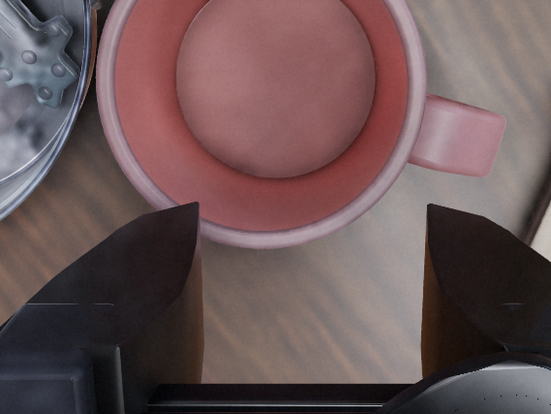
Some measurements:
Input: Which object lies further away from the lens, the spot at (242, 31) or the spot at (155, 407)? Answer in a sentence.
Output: Of the spot at (242, 31) and the spot at (155, 407), the one farther from the camera is the spot at (242, 31).
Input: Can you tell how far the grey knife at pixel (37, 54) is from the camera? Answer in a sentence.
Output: Along the camera's viewing axis, the grey knife at pixel (37, 54) is 0.173 m out.
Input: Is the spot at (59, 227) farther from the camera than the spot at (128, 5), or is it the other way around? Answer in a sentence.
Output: In terms of distance to the camera, between the spot at (59, 227) and the spot at (128, 5) the larger belongs to the spot at (59, 227).
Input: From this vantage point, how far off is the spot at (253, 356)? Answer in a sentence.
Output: From where the picture was taken, the spot at (253, 356) is about 0.195 m away.
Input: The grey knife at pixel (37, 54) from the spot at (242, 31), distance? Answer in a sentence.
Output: As the crow flies, the grey knife at pixel (37, 54) to the spot at (242, 31) is 0.046 m.
